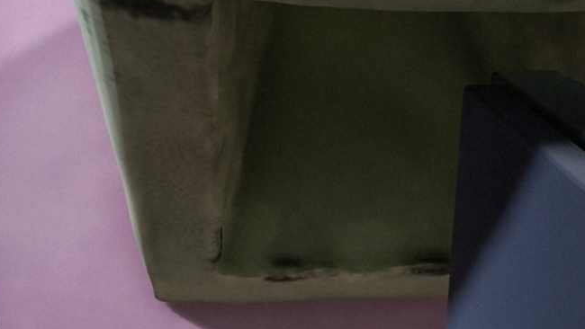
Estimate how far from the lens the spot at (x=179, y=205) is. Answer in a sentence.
Relative to the camera, the spot at (x=179, y=205) sits at a depth of 4.1 inches.
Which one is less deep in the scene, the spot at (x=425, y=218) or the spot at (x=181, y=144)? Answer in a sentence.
Between the spot at (x=425, y=218) and the spot at (x=181, y=144), the one that comes first in depth is the spot at (x=181, y=144).
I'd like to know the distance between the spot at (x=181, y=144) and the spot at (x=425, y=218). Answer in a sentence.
The distance separating the spot at (x=181, y=144) and the spot at (x=425, y=218) is roughly 2.1 inches.
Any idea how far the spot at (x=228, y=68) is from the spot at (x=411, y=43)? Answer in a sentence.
As the crow flies, the spot at (x=228, y=68) to the spot at (x=411, y=43) is 2.3 inches.
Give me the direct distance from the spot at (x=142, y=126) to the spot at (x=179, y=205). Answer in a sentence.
From the spot at (x=142, y=126) to the spot at (x=179, y=205) it is 0.7 inches.
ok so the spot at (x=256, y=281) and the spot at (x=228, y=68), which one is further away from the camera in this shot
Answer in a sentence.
Of the spot at (x=256, y=281) and the spot at (x=228, y=68), the more distant from the viewpoint is the spot at (x=256, y=281).
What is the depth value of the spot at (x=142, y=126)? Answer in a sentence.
Relative to the camera, the spot at (x=142, y=126) sits at a depth of 3.5 inches.
